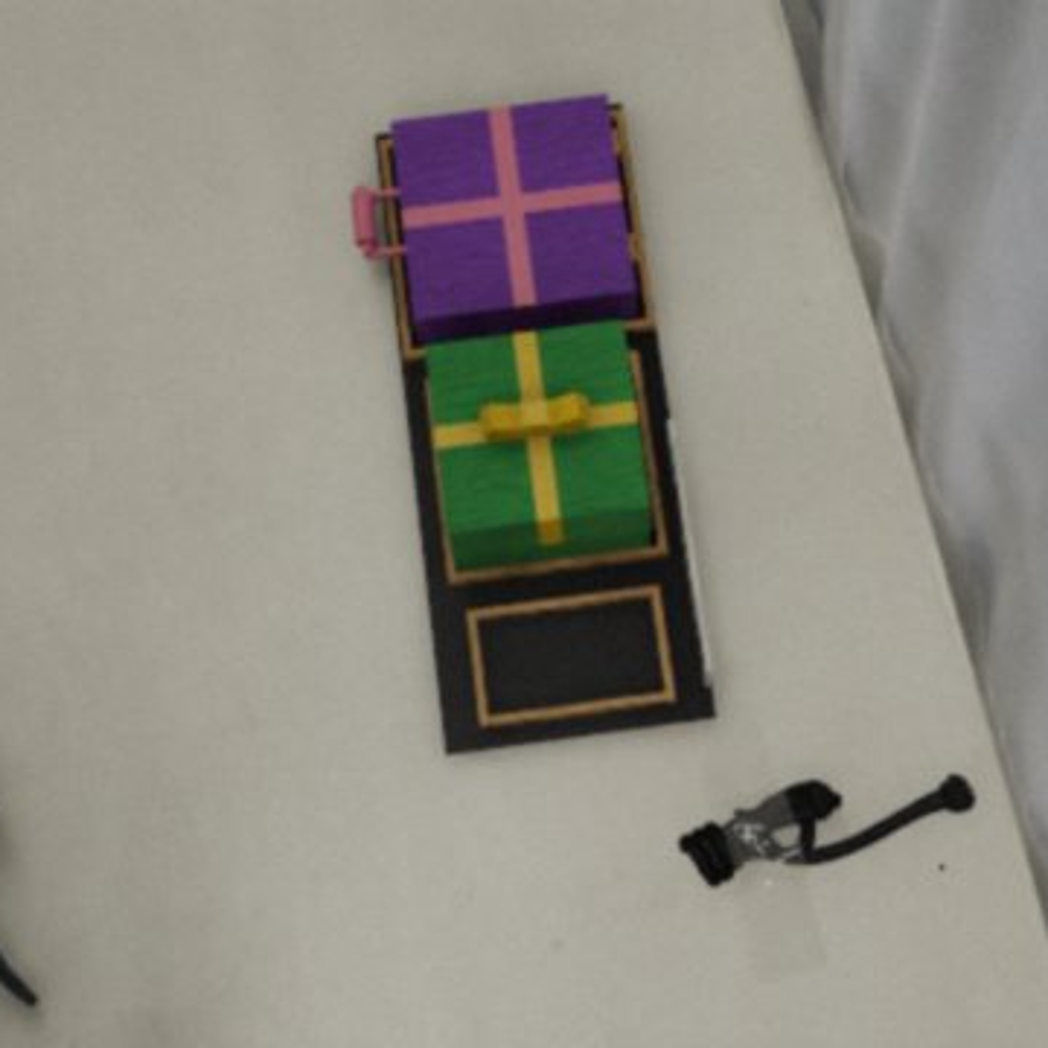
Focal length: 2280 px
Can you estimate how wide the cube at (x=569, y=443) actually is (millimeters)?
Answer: about 88 mm
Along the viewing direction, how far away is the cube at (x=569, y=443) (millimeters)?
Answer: about 998 mm
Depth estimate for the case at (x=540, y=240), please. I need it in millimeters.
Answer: about 1065 mm
